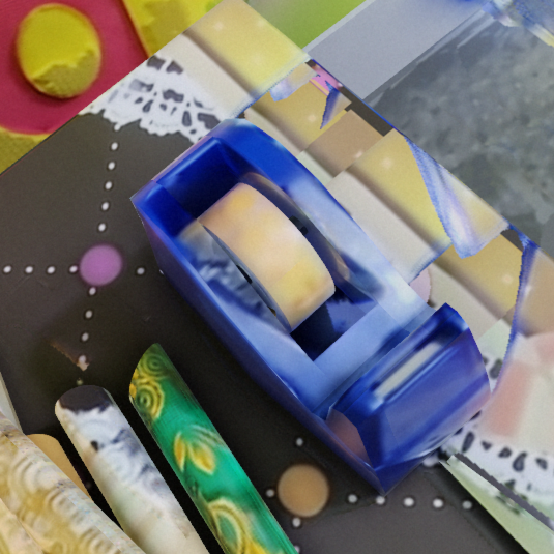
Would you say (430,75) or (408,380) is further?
(430,75)

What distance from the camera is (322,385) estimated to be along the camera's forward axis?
0.704ft

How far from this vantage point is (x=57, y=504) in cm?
21.1

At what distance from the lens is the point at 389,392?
193 millimetres

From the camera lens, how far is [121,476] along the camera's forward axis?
0.22 metres

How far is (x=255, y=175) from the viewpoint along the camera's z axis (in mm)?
219

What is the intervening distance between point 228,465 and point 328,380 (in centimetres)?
3.6

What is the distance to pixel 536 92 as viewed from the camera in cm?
55.6

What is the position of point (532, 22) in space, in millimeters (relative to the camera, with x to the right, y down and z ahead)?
(170, -169, 579)

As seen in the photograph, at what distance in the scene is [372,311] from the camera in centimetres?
21.9

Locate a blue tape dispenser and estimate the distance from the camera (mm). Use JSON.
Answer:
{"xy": [432, 376], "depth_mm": 200}

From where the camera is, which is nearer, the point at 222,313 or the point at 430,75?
the point at 222,313

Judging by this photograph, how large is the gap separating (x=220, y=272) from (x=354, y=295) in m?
0.05

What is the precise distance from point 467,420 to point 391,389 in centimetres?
4.9

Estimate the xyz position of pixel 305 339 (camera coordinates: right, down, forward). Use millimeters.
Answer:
(8, 17, 237)

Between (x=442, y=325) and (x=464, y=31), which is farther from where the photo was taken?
(x=464, y=31)

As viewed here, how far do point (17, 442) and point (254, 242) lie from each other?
0.277 ft

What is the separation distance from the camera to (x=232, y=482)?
0.725 feet
